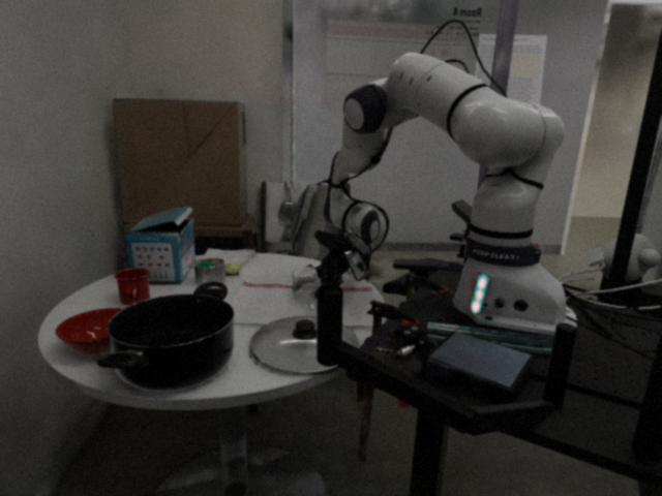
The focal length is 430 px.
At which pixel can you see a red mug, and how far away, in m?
(131,292), 1.165 m

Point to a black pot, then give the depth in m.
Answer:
(123, 328), 0.912 m

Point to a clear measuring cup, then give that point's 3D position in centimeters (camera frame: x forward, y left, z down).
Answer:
[309, 283], at (117.3, 5.8, 9.7)

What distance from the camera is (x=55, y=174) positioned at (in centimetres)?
150.0

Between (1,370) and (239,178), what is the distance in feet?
3.576

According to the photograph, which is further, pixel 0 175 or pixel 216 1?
pixel 216 1

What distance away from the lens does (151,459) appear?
5.323 feet

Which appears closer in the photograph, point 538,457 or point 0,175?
point 0,175

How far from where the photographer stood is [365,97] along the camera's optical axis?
0.911m

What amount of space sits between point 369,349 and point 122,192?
1549 mm

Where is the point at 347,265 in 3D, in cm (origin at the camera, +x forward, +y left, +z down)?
(126.3, -4.7, 5.0)

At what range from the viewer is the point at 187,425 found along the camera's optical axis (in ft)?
5.925

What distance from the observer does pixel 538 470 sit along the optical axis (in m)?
1.620

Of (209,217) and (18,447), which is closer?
(18,447)

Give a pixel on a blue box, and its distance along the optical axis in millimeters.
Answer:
[163,231], 1299 millimeters

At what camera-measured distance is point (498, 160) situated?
0.699 m

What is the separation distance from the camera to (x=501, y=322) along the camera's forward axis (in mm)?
769

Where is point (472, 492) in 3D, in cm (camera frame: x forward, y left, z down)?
(151.7, -49.9, 86.4)

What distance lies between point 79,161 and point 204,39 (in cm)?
91.0

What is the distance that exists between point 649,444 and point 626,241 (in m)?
0.573

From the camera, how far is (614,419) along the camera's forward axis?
62.3cm
